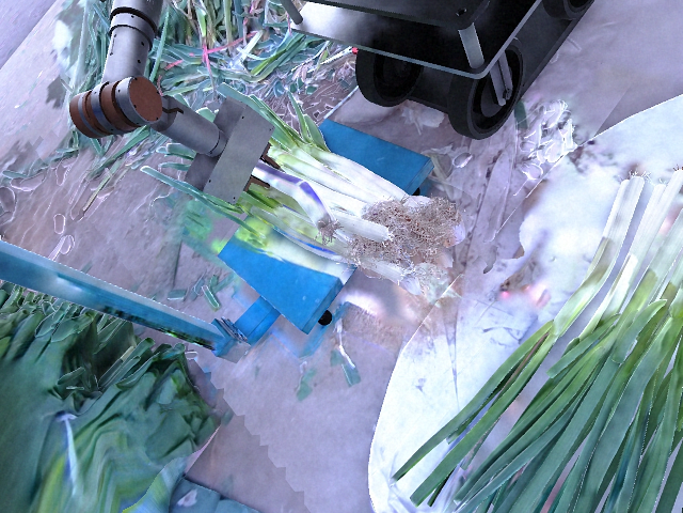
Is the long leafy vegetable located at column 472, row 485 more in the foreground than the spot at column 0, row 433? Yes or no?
yes
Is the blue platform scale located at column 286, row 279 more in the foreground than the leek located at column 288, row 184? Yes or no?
no
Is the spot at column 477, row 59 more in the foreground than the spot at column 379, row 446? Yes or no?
yes
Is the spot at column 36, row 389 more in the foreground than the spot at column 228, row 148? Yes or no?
no
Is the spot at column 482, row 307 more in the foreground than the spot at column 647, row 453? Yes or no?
no
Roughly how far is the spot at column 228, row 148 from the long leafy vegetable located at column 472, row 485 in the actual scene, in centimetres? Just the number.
60.9
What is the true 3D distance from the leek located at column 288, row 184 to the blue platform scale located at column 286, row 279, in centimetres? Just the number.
22.2
